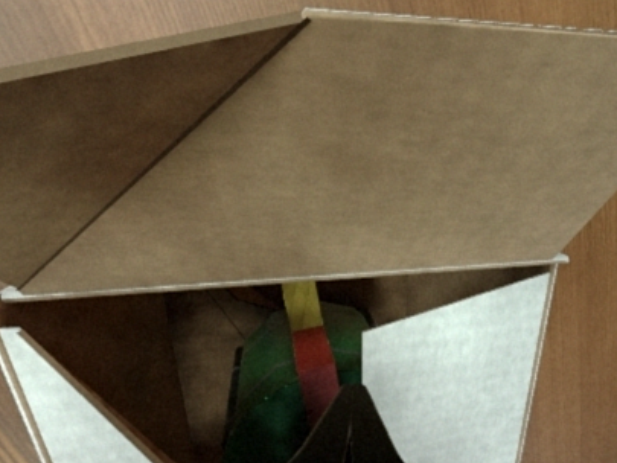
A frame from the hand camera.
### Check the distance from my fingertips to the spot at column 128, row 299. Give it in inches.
About 4.3 inches

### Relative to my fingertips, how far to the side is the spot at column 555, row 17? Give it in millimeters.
Right by 103 millimeters

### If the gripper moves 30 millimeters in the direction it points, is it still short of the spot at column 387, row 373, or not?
No

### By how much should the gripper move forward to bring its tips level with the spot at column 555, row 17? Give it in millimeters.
About 175 millimeters

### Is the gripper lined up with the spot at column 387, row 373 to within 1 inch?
Yes

